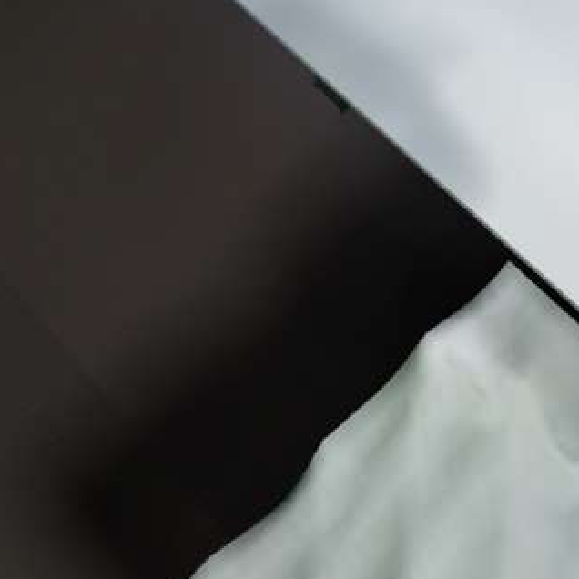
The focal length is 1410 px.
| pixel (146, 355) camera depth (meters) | 1.9 |
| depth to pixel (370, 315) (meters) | 1.8 |
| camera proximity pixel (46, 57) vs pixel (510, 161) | pixel (510, 161) |
